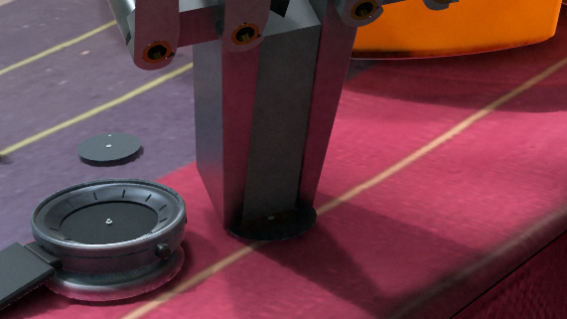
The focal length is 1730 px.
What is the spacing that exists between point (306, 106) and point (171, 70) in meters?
0.120

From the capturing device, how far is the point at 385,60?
0.487 metres

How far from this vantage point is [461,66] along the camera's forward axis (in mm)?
479

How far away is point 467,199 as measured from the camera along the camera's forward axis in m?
0.408

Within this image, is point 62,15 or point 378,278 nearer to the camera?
point 378,278

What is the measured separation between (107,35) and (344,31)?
170 millimetres

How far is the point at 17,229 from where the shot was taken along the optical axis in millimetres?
410

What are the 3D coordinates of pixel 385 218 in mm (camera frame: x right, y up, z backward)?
(24, -14, -402)

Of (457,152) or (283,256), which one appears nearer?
(283,256)

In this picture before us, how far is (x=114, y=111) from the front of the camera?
0.467 meters

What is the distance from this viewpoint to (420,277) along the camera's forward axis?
0.376 metres

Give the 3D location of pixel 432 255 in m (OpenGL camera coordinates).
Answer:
(0.033, -0.021, -0.385)

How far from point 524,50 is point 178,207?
0.453 feet

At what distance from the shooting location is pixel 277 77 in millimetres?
367

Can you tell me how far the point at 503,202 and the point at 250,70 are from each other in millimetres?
79

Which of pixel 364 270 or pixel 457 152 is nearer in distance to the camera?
pixel 364 270

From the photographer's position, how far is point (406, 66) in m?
0.482
